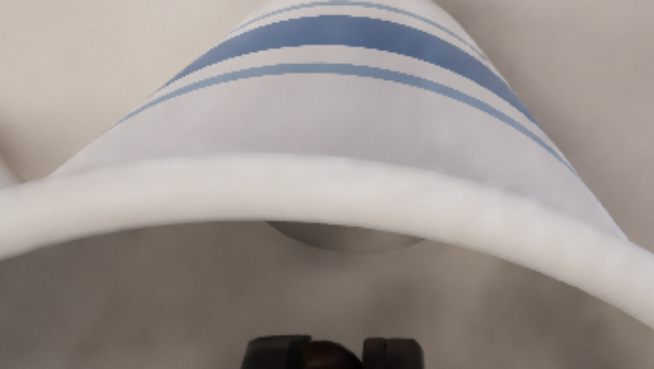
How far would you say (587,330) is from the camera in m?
0.108

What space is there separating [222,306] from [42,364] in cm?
4.5

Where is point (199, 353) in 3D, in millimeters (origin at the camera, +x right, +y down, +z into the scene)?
(-21, 28, 136)

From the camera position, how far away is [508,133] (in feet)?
0.243

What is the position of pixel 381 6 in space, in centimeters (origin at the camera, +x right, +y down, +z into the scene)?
(0.8, -2.7, 11.9)

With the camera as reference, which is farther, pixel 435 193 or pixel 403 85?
pixel 403 85

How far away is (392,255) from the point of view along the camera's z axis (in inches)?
6.66

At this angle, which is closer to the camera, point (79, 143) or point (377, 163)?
point (377, 163)

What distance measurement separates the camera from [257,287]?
6.11 inches

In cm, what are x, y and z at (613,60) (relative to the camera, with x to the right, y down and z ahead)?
(5.8, -2.5, 15.5)

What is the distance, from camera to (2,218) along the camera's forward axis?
0.046 meters

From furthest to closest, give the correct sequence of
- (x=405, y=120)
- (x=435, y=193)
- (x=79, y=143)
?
1. (x=79, y=143)
2. (x=405, y=120)
3. (x=435, y=193)

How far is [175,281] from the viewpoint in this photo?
0.139 meters

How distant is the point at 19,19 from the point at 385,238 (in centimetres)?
8.5

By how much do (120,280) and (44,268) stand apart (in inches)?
0.94

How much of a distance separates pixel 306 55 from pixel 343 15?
0.025 meters

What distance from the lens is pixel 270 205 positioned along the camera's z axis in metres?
0.044

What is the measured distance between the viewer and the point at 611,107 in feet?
0.524

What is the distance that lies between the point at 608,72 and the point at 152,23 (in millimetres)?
92

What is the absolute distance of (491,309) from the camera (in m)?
0.139

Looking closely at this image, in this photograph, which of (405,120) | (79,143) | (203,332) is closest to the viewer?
(405,120)

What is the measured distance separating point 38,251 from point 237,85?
0.037m

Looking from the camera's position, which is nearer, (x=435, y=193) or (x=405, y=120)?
(x=435, y=193)
